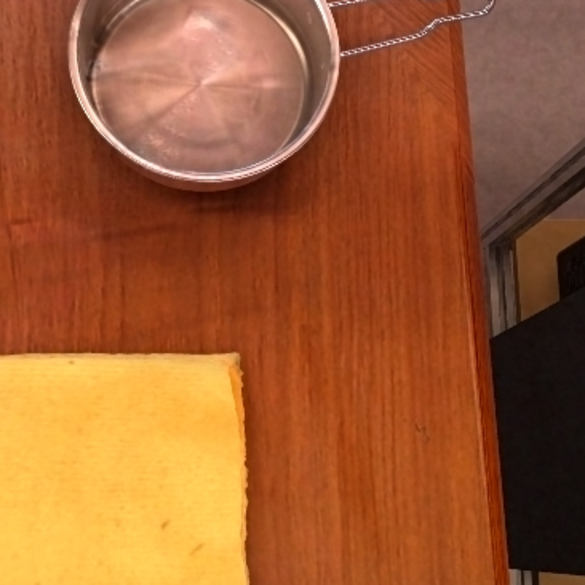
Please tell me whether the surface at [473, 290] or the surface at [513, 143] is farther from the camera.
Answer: surface at [513, 143]
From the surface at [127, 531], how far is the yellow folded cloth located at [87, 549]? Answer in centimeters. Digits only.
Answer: 1.5
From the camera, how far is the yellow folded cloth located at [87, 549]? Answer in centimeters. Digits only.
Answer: 35.9
